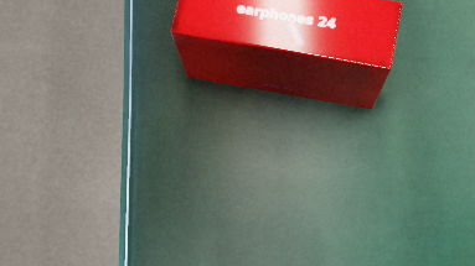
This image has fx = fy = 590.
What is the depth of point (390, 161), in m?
0.370
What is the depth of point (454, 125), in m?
0.372
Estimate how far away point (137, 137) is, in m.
0.380
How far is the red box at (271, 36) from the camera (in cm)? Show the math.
Real size: about 12.1 cm
Edge pixels: (173, 20), (393, 56)
Size in pixels = sqrt((393 - 173)^2 + (56 - 20)^2) = 223 px
Depth = focal length * real size / size in pixels = 590 * 12.1 / 223 = 32.0 cm
